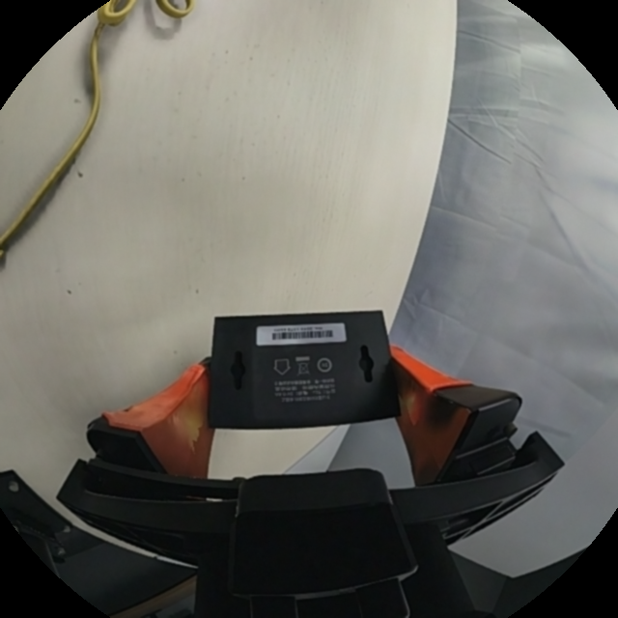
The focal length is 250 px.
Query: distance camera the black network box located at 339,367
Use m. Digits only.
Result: 0.108
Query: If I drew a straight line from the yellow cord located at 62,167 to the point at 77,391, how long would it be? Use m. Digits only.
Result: 0.135
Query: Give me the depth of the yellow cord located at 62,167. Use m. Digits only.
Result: 0.061
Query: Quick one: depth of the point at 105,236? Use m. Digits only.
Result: 0.099
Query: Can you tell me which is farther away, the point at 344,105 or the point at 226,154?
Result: point at 344,105
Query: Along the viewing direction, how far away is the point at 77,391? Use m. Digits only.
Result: 0.111
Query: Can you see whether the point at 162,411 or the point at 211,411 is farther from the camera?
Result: point at 211,411
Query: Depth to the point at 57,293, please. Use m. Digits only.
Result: 0.087
